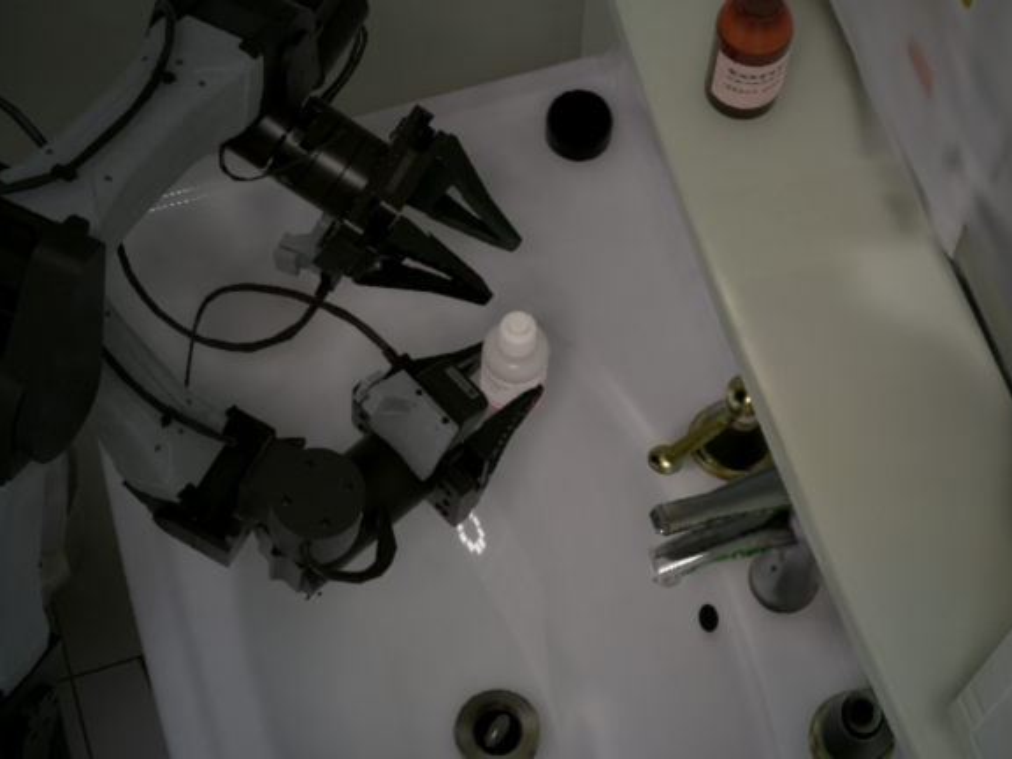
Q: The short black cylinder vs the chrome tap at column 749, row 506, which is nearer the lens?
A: chrome tap
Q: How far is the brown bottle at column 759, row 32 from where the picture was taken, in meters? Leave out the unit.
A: 1.065
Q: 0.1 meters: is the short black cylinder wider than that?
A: no
